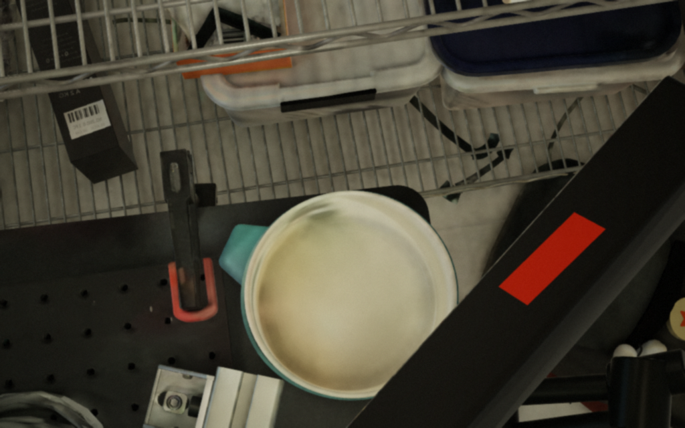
(1) Estimate, in the real 3D scene, the distance from the long black box at (89, 118) to the spot at (609, 232). Reply in plain English.
Solution: Between the long black box at (89, 118) and the spot at (609, 232), the distance is 0.946 m.
(2) Estimate, in the real 3D scene, the distance from the spot at (249, 263) to the spot at (110, 127). Reply in plain English.
Solution: Between the spot at (249, 263) and the spot at (110, 127), the distance is 0.656 m.
(3) Estimate, in the real 3D scene, the distance from the spot at (218, 395) to the spot at (221, 65). Reply in plain English.
Solution: Between the spot at (218, 395) and the spot at (221, 65), the distance is 0.273 m.
(4) Estimate, in the real 3D scene, the distance from the spot at (661, 237) to the spot at (434, 410). Reply in plain English.
Solution: Between the spot at (661, 237) and the spot at (434, 410), the distance is 0.104 m.
(5) For this image, determine the depth of the long black box at (89, 118). Reply in plain English.
Solution: In this image, the depth of the long black box at (89, 118) is roughly 1.167 m.
(6) 2 m: is the spot at (221, 65) farther than that from the camera? Answer yes or no.
Solution: No
(7) In this photo, does the spot at (609, 232) lie less than 0.24 m from the point the shot was taken from? Answer yes or no.
Solution: No
(8) Say which is nearer to the lens: the spot at (434, 410) or the spot at (218, 395). Reply in plain English.
Solution: Comparing the spot at (434, 410) with the spot at (218, 395), the nearer to the camera is the spot at (434, 410).
